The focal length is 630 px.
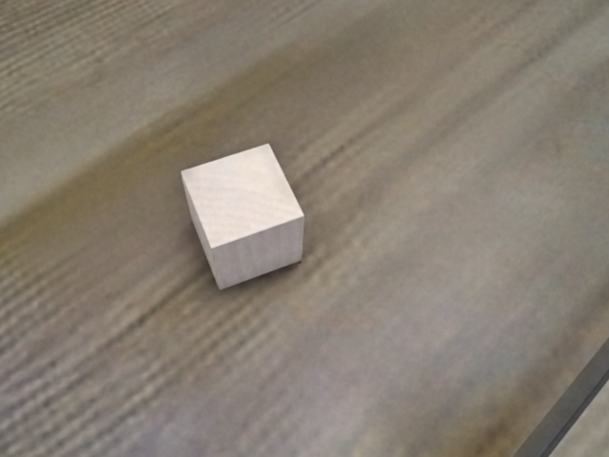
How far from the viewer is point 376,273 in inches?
8.32

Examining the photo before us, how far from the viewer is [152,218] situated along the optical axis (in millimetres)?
219

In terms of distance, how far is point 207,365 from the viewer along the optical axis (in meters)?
0.194

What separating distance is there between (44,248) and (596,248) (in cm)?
19.0

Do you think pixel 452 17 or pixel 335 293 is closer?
pixel 335 293

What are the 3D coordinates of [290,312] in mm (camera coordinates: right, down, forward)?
(-4, 27, 203)

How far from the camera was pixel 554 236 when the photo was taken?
22.1 centimetres

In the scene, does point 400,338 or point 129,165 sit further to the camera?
point 129,165

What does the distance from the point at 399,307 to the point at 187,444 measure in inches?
3.08

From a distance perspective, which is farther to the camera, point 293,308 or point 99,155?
point 99,155

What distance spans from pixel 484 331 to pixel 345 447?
59 mm

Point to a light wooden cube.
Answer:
(256, 197)

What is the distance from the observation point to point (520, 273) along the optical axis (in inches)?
8.39

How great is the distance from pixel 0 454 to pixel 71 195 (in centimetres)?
8.8

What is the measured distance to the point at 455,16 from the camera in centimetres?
27.4

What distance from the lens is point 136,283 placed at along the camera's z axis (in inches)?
8.15

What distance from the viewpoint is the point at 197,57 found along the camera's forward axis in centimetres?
25.8

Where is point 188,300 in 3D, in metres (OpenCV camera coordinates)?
(-0.038, 0.023, 0.204)
